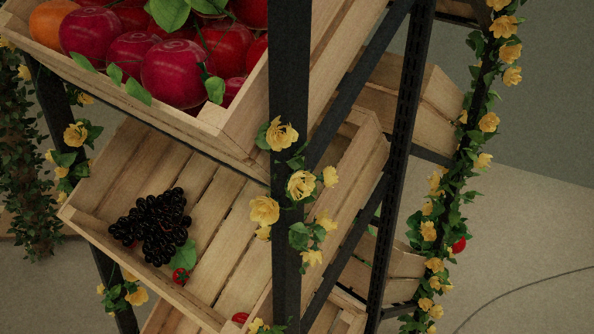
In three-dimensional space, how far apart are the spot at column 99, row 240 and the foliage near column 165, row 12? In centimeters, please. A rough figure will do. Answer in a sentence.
From the spot at column 99, row 240 to the foliage near column 165, row 12 it is 44 cm.
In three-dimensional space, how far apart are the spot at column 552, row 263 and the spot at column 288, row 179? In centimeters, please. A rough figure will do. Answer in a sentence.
From the spot at column 552, row 263 to the spot at column 288, row 179 it is 183 cm.
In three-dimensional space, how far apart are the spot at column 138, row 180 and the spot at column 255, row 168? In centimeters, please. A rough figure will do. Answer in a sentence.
From the spot at column 138, row 180 to the spot at column 255, row 168 it is 54 cm.
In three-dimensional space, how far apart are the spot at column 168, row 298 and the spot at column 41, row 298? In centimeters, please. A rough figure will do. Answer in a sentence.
From the spot at column 168, row 298 to the spot at column 41, row 298 it is 133 cm.
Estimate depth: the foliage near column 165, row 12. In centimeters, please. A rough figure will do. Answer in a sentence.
The foliage near column 165, row 12 is at a depth of 57 cm.
